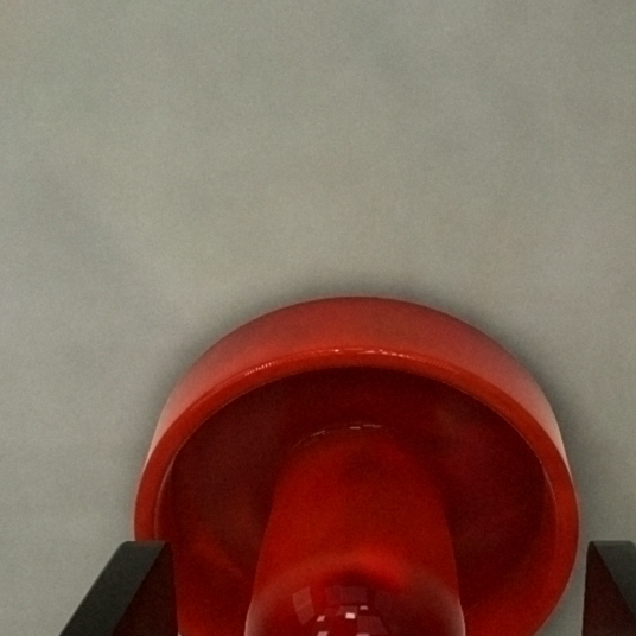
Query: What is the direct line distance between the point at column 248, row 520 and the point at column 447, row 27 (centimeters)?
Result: 9.0 cm
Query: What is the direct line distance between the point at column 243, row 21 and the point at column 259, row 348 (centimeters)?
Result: 4.8 cm
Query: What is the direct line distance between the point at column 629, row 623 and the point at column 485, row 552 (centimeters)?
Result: 7.0 cm
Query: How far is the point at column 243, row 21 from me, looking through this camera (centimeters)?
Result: 15.7 cm
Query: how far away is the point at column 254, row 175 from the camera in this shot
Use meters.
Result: 0.167 m
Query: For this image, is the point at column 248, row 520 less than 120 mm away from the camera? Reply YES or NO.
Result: NO
